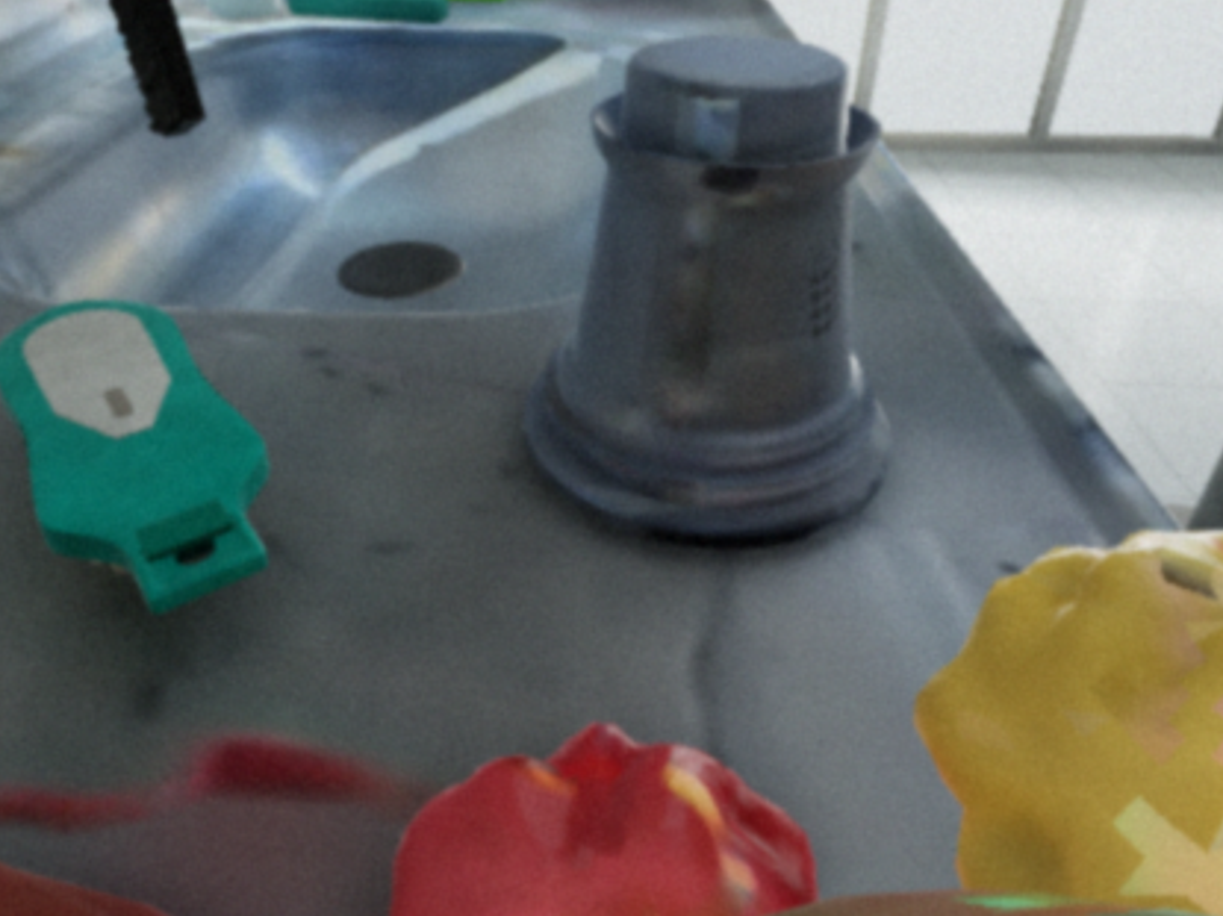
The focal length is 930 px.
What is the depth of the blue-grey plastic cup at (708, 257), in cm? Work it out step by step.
Physical size ~ 12.3 cm
Edge pixels: (708, 36), (708, 547)
Size in the image = 547 - 36 = 511 px
Distance from the camera = focal length * physical size / size in the image = 930 * 12.3 / 511 = 22.4 cm
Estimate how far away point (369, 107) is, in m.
0.738
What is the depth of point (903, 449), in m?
0.263
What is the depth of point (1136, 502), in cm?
23.3
